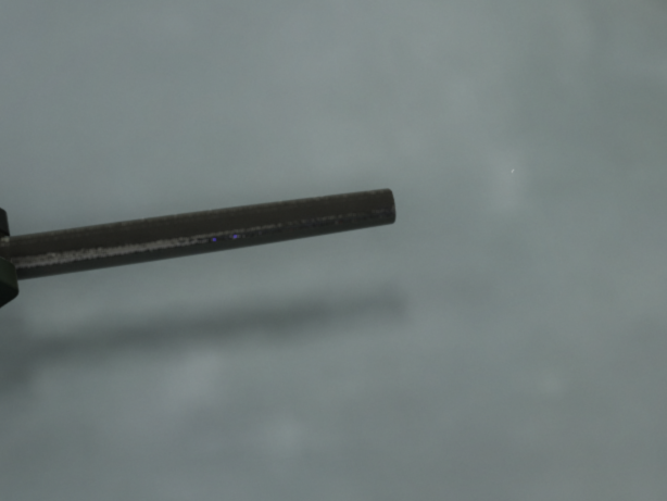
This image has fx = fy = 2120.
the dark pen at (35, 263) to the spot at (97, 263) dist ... 13 millimetres.
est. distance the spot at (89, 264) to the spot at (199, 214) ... 26 millimetres.
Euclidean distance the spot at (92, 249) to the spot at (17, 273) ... 16 millimetres.
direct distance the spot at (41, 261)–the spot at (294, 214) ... 55 millimetres.
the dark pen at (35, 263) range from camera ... 445 millimetres.
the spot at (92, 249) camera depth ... 446 millimetres.
